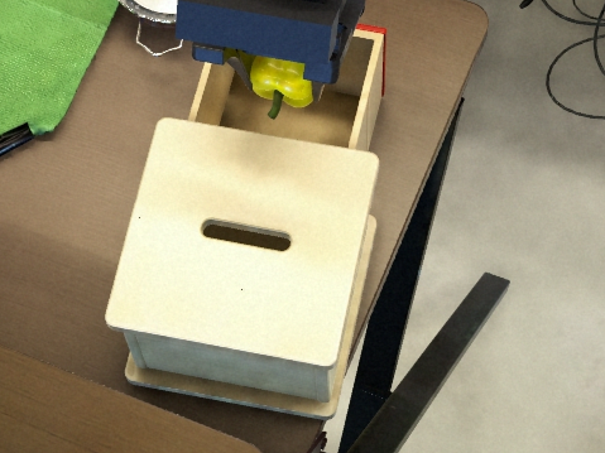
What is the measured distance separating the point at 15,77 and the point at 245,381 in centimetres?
29.9

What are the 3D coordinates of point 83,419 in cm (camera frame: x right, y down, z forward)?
(-13.2, 11.7, 107.8)

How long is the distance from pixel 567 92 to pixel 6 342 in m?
0.994

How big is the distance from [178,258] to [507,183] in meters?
0.940

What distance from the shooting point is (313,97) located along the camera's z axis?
1182 millimetres

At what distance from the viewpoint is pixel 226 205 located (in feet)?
3.754

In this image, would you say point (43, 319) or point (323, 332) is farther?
point (43, 319)

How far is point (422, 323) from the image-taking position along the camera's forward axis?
6.427 feet

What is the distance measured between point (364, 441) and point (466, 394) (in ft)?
1.827

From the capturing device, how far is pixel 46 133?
4.224ft

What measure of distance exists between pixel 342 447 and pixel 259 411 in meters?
0.383

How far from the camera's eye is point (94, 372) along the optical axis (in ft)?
4.014

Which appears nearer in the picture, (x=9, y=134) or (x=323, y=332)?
(x=323, y=332)

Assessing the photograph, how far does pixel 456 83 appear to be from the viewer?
1294 mm

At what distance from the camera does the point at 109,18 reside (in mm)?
1324

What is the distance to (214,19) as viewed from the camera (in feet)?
3.334

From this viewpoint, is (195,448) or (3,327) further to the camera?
(3,327)

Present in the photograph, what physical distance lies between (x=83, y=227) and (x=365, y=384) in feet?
1.166

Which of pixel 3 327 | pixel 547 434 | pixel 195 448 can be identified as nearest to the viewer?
pixel 195 448

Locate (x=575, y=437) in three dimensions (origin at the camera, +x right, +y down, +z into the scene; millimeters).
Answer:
(290, 224, 1901)

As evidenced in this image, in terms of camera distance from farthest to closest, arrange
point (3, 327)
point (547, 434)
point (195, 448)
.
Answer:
point (547, 434) → point (3, 327) → point (195, 448)

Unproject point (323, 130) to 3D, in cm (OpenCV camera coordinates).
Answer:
(1.5, -6.8, 126.9)

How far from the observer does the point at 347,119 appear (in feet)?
4.172
